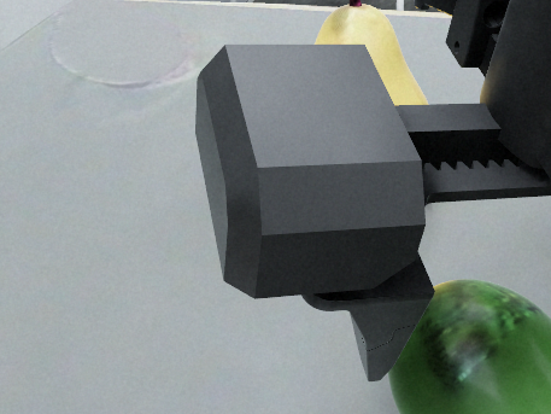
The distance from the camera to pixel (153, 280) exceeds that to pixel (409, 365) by 12.4cm.
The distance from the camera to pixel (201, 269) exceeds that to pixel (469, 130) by 19.6cm.
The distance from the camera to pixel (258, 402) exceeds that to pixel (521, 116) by 13.3cm.
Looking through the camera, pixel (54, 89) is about 55.0cm away.
